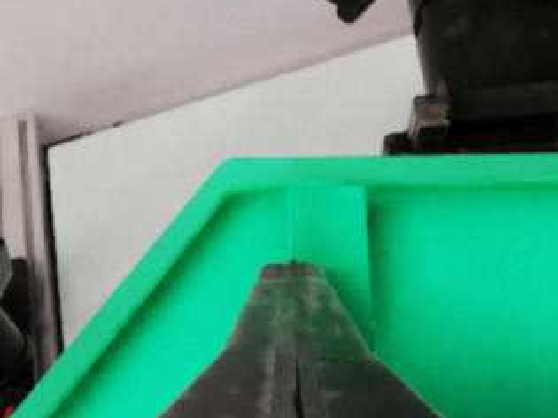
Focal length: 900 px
(1) Could you check which is nearer to the camera, the surface at (383, 264) or the surface at (240, 133)?
Solution: The surface at (383, 264) is the nearer one.
(2) Could you check which is nearer to the camera, the surface at (486, 241) or the surface at (220, 372)?
Solution: The surface at (220, 372) is the nearer one.
(3) Could you check which is nearer to the camera, the surface at (130, 15) or the surface at (257, 388)?
Solution: The surface at (257, 388) is the nearer one.
